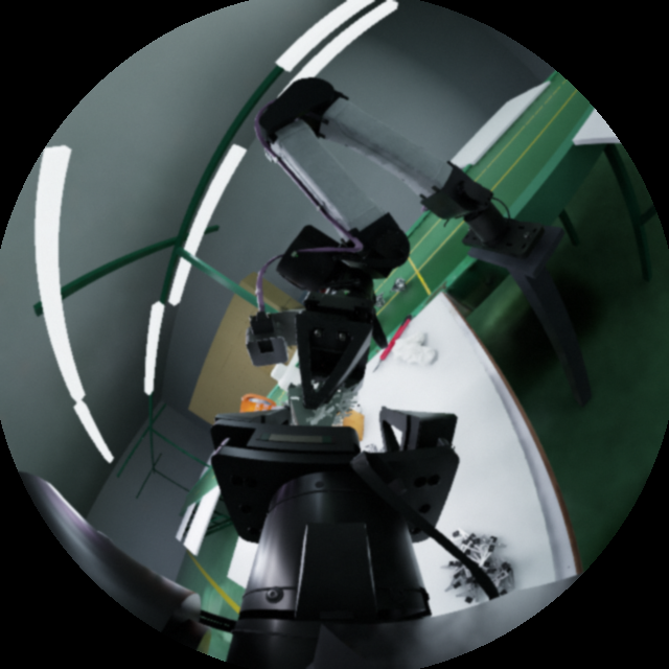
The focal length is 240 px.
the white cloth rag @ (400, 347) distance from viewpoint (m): 0.462
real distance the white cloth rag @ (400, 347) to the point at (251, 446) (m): 0.414
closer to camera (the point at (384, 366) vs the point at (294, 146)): point at (294, 146)
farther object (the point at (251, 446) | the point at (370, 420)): point at (370, 420)
